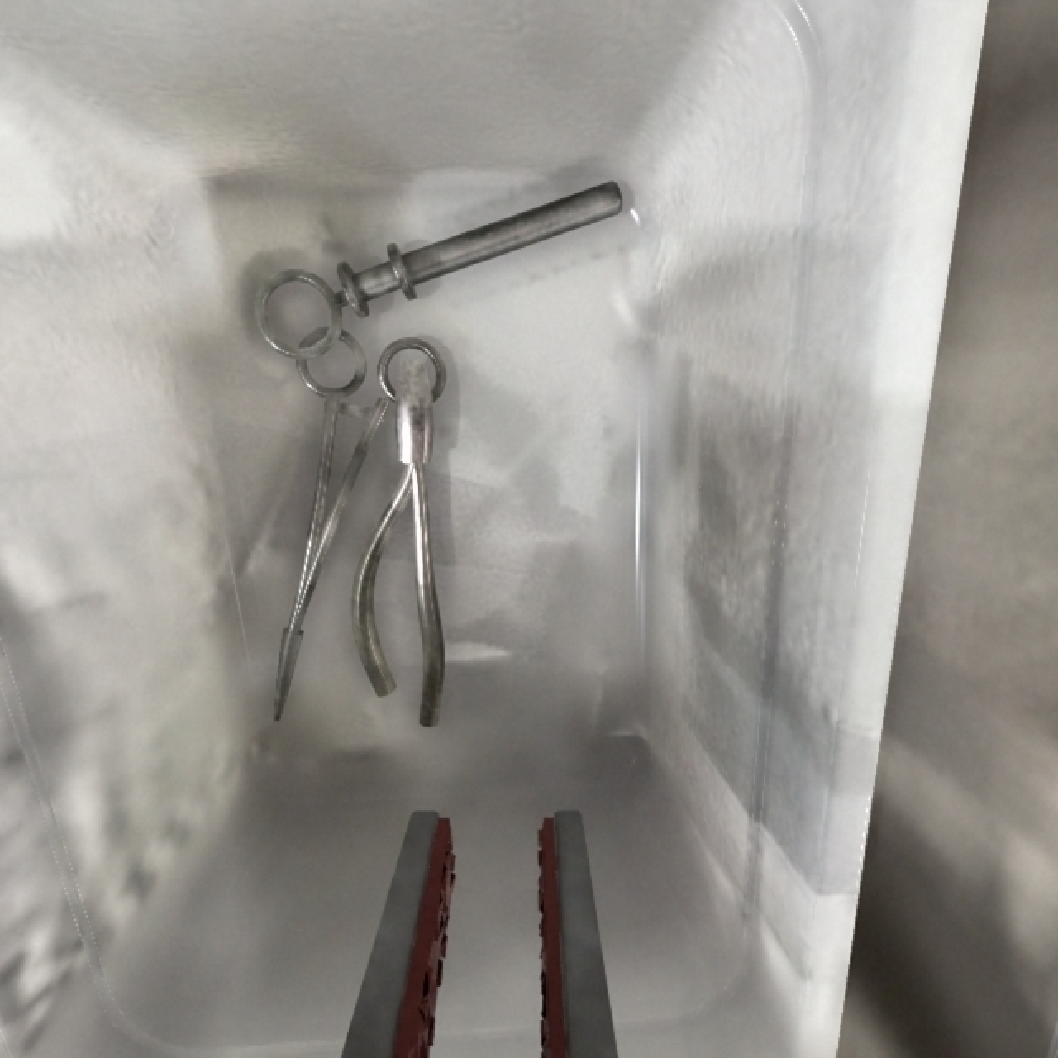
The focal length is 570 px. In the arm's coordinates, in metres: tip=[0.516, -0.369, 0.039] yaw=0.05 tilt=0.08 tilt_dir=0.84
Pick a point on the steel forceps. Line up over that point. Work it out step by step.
Steel forceps: pixel (419, 435)
Going straight down, the gripper lands at: (495, 608)
Offset right in the image ≈ -0.025 m
Offset up in the image ≈ 0.071 m
Image right, in the arm's axes = (cos(yaw), sin(yaw)) = (cos(0.05), sin(0.05)) = (0.999, 0.050)
Image up, in the arm's axes = (-sin(yaw), cos(yaw)) = (-0.050, 0.999)
Move = offset right * image right + offset up * image up = -0.025 * (0.999, 0.050) + 0.071 * (-0.050, 0.999) = (-0.029, 0.070) m
Target = tip + move = (0.516, -0.369) + (-0.029, 0.070) = (0.487, -0.299) m
Distance to move = sqrt((-0.029)^2 + 0.070^2) = 0.076 m
Already lined up (within 0.02 m)? 0.076 >= 0.02, so no
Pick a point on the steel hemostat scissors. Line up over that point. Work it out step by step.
Steel hemostat scissors: pixel (288, 662)
Going straight down, the gripper lands at: (495, 608)
Offset right in the image ≈ -0.084 m
Offset up in the image ≈ -0.019 m
Image right, in the arm's axes = (cos(yaw), sin(yaw)) = (cos(0.05), sin(0.05)) = (0.999, 0.050)
Image up, in the arm's axes = (-sin(yaw), cos(yaw)) = (-0.050, 0.999)
Move = offset right * image right + offset up * image up = -0.084 * (0.999, 0.050) + (-0.019) * (-0.050, 0.999) = (-0.083, -0.023) m
Target = tip + move = (0.516, -0.369) + (-0.083, -0.023) = (0.433, -0.392) m
Distance to move = sqrt((-0.083)^2 + (-0.023)^2) = 0.086 m
Already lined up (within 0.02 m)? 0.086 >= 0.02, so no
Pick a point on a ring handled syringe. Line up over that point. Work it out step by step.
Ring handled syringe: pixel (450, 260)
Going straight down, the gripper lands at: (495, 608)
Offset right in the image ≈ -0.013 m
Offset up in the image ≈ 0.129 m
Image right, in the arm's axes = (cos(yaw), sin(yaw)) = (cos(0.05), sin(0.05)) = (0.999, 0.050)
Image up, in the arm's axes = (-sin(yaw), cos(yaw)) = (-0.050, 0.999)
Move = offset right * image right + offset up * image up = -0.013 * (0.999, 0.050) + 0.129 * (-0.050, 0.999) = (-0.019, 0.128) m
Target = tip + move = (0.516, -0.369) + (-0.019, 0.128) = (0.497, -0.241) m
Distance to move = sqrt((-0.019)^2 + 0.128^2) = 0.129 m
Already lined up (within 0.02 m)? 0.129 >= 0.02, so no
